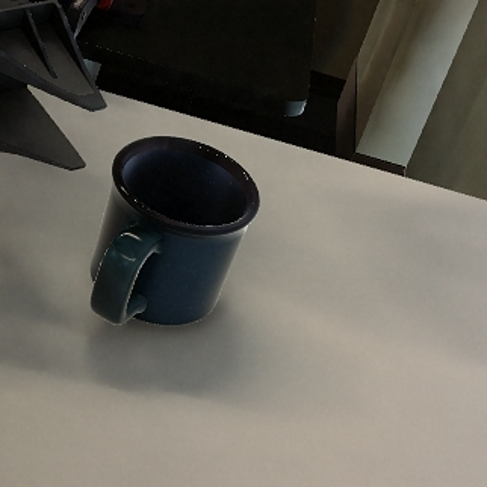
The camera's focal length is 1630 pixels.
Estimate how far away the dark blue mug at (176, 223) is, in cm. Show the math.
True span ≈ 13.4 cm
Endpoints: (154, 324), (195, 140)
Span in the image = √((195 − 154)² + (324 − 140)²) = 189 px
Depth = focal length × true span ÷ span in the image = 1630 × 13.4 ÷ 189 = 115.6 cm
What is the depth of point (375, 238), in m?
1.310
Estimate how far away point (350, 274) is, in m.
1.262
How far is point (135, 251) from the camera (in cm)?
107.0
